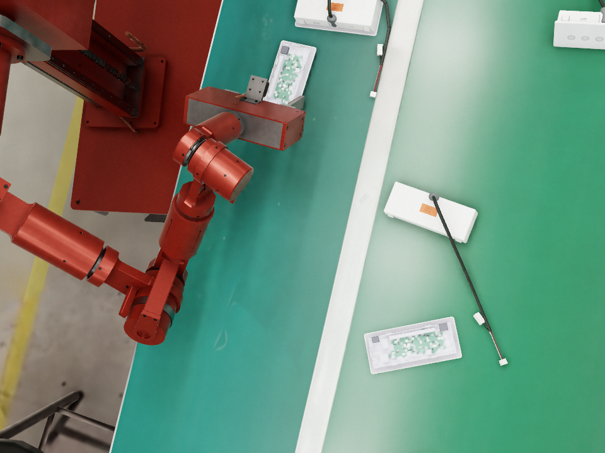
- farther from camera: the stool @ <13, 446> or pixel <305, 31>?
- The stool @ <13, 446>.
- farther from camera: pixel <131, 197> or the cable @ <484, 319>?
- Pixel <131, 197>.
- farther from camera: pixel <510, 27> or pixel <65, 156>?
- Pixel <65, 156>.
- What's the depth to pixel <562, 213>?
- 1.33 m.
